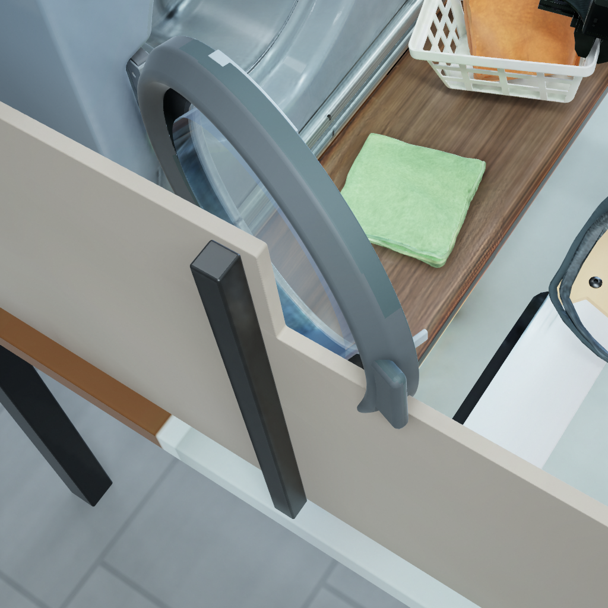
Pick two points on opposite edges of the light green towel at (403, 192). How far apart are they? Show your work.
Actual size ~ 10.5 cm
Endpoints: (349, 171), (465, 216)
Apparent size = sqrt((465 - 349)**2 + (216 - 171)**2) = 124 px
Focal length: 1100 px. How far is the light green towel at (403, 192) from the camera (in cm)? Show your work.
Distance = focal length * actual size / apparent size = 1100 * 10.5 / 124 = 93.1 cm
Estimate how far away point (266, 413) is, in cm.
70.0
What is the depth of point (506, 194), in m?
0.90
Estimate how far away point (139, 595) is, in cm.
164.5
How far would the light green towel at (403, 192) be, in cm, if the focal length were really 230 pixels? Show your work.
Distance = focal length * actual size / apparent size = 230 * 10.5 / 124 = 19.5 cm
